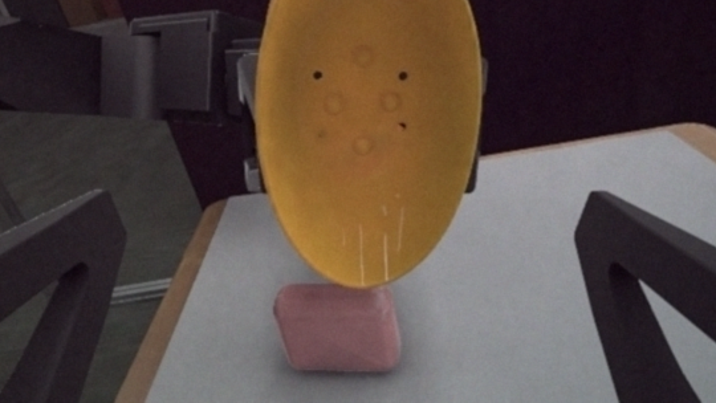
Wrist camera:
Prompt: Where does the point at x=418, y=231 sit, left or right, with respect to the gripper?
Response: right

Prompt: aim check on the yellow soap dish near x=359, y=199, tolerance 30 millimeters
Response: no

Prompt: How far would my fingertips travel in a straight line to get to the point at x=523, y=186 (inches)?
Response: 16

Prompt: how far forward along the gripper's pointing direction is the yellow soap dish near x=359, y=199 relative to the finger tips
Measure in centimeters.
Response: 8

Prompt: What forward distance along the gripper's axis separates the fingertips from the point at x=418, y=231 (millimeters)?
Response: 59

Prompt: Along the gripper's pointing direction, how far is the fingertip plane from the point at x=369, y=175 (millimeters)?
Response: 82

